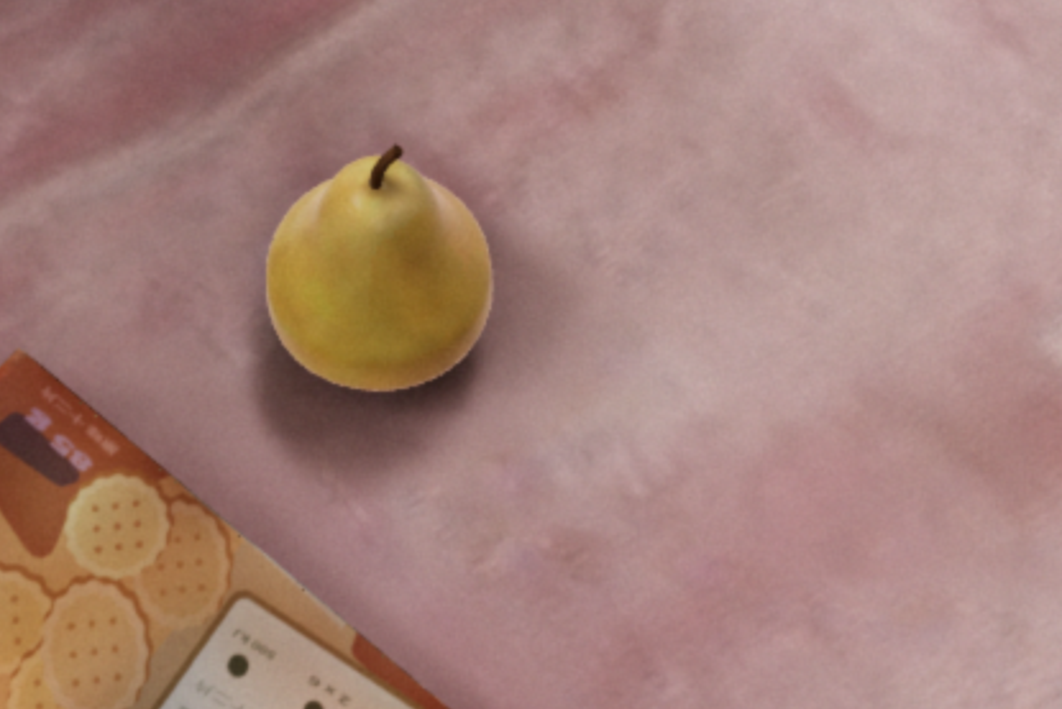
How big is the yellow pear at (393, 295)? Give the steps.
Actual span ~ 7.4 cm
Opposite edges: (298, 199), (458, 360)
Span in pixels = sqrt((458 - 298)**2 + (360 - 199)**2) = 227 px
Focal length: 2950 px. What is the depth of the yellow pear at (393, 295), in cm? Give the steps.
Depth = focal length * actual span / span in pixels = 2950 * 7.4 / 227 = 96.2 cm
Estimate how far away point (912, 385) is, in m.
0.999
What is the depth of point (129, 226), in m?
0.979
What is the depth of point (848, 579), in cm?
96.7
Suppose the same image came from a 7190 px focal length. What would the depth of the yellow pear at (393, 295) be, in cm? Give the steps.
Depth = focal length * actual span / span in pixels = 7190 * 7.4 / 227 = 234.4 cm
